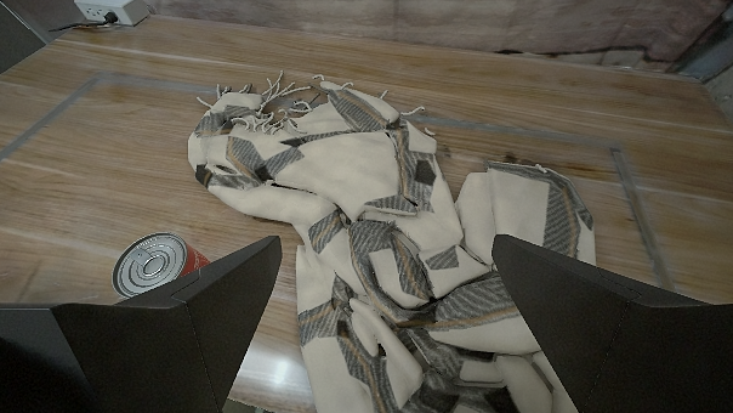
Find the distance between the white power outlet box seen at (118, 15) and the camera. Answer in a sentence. The camera is 66.4 centimeters from the white power outlet box seen at (118, 15).
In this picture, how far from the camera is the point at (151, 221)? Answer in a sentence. The camera is 39.4 centimeters from the point at (151, 221).
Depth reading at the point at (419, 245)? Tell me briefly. Estimated at 35.1 centimeters.
